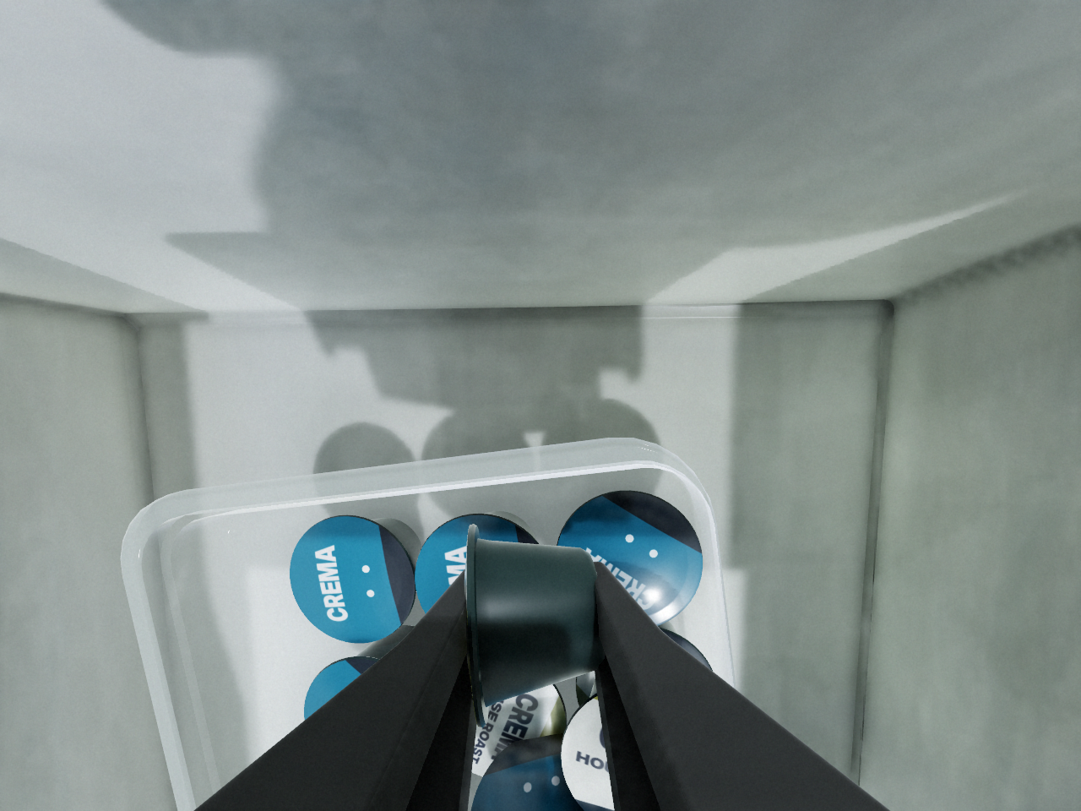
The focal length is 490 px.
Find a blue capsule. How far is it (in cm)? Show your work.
Location: (348, 591)
Opposite edges: (344, 642), (361, 517)
Size in pixels = √((361 - 344)² + (642 - 517)²) = 126 px
Physical size ≈ 3.9 cm
Depth = focal length · physical size / size in pixels = 490 · 3.9 / 126 = 15.2 cm
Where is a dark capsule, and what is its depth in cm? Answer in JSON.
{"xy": [524, 589], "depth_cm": 9.3}
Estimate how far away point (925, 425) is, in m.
0.123
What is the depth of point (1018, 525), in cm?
9.4
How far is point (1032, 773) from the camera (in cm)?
9.1
